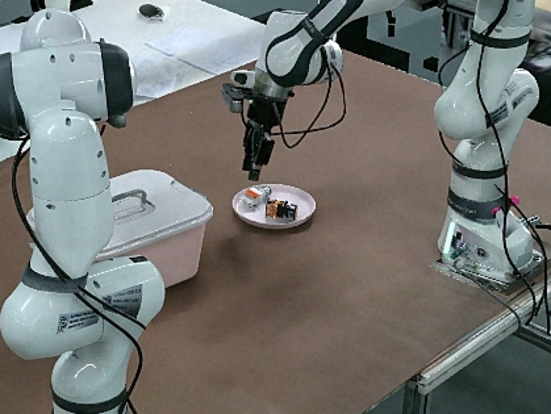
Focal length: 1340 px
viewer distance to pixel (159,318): 258 cm
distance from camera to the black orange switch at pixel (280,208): 292 cm
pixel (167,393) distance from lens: 237 cm
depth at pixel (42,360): 245 cm
